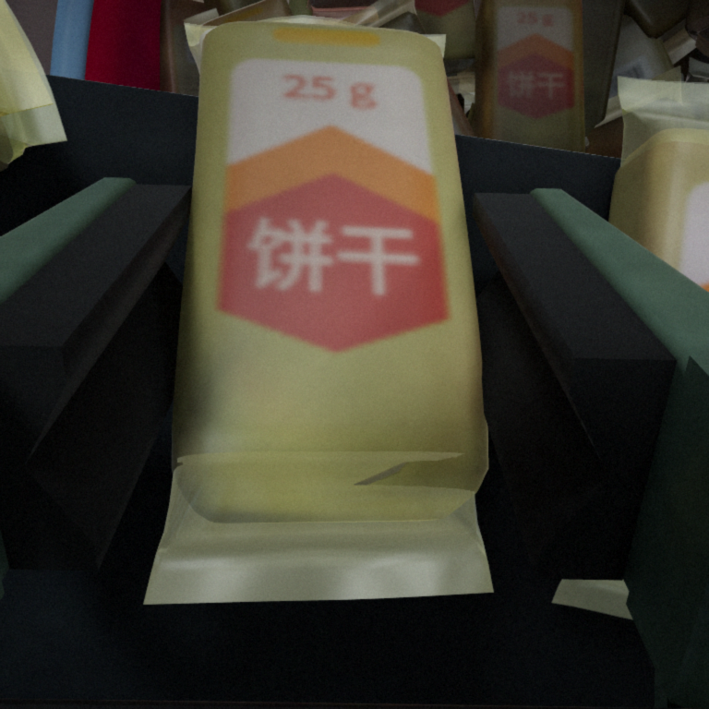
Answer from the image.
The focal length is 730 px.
> Based on this photo, what's the distance between the point at column 210, row 633 and the point at column 353, row 350 (m)? Roughly is fine.
0.07 m
> Any idea how far the point at column 671, row 172 is from the loose yellow packet at pixel column 320, row 254 (m)? Roughly is fine.
0.06 m
> Compute the depth of the loose yellow packet at pixel column 320, row 254 in camera coordinates. [m] Roughly is fine.
0.09 m
> camera to the point at column 270, row 698 distance pls
[m] Roughly is fine.
0.13 m
> Quick one: the point at column 353, row 350 or the point at column 631, row 303, which is farther out from the camera?
the point at column 353, row 350
> Is the point at column 671, row 172 more distant from the camera than 0.3 m?
no
